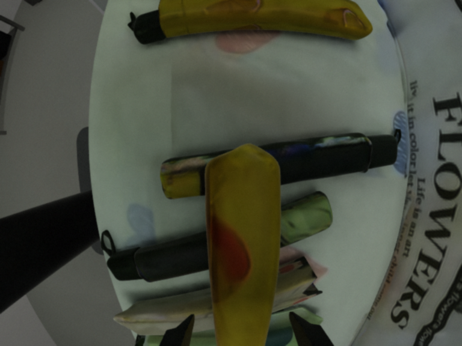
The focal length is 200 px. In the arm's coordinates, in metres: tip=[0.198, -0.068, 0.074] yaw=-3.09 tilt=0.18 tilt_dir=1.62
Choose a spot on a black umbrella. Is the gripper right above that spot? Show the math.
Black umbrella: at (186, 257)
Spot straight below the gripper: (240, 292)
Offset right in the image ≈ -0.051 m
Offset up in the image ≈ 0.031 m
Image right, in the arm's axes = (cos(yaw), sin(yaw)) = (cos(-3.09), sin(-3.09)) = (-0.999, -0.052)
Image up, in the arm's axes = (-sin(yaw), cos(yaw)) = (0.052, -0.999)
Move = offset right × image right + offset up × image up = -0.051 × (-0.999, -0.052) + 0.031 × (0.052, -0.999) = (0.053, -0.028) m
Goal = tip + move = (0.198, -0.068) + (0.053, -0.028) = (0.251, -0.096) m
Length of the move = √(0.053² + (-0.028)²) = 0.060 m
Lined up (within 0.02 m)? 0.060 ≥ 0.02, so no
